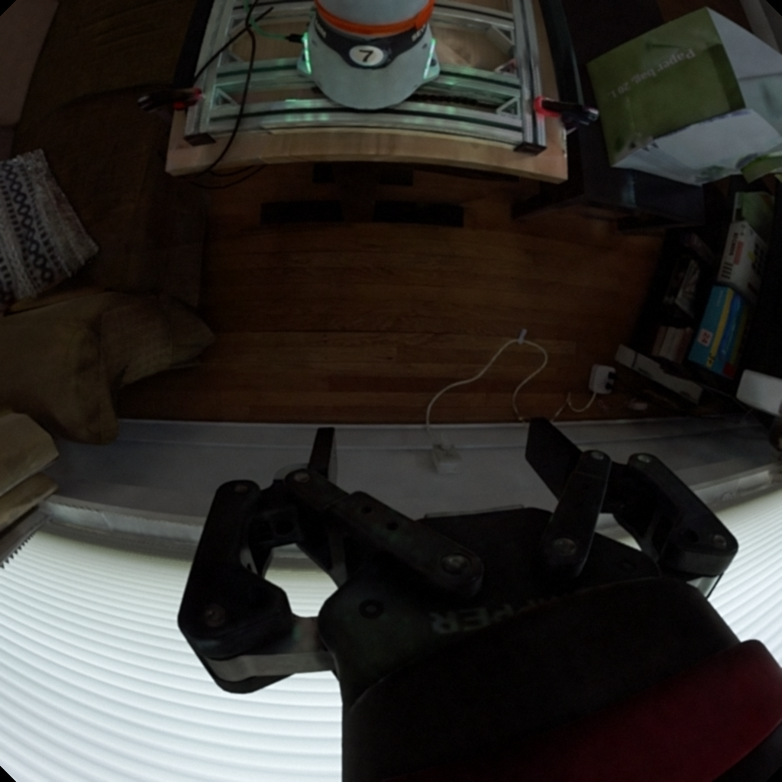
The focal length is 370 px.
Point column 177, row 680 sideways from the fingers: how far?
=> left 247 millimeters
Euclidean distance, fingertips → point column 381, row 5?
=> approx. 342 millimeters
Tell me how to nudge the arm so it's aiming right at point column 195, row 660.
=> left 234 millimeters / down 310 millimeters
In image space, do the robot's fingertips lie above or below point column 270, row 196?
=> below
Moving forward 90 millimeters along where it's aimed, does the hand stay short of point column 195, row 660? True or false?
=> false
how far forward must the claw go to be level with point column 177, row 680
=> approx. 15 millimeters
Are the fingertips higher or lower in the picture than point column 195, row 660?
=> higher
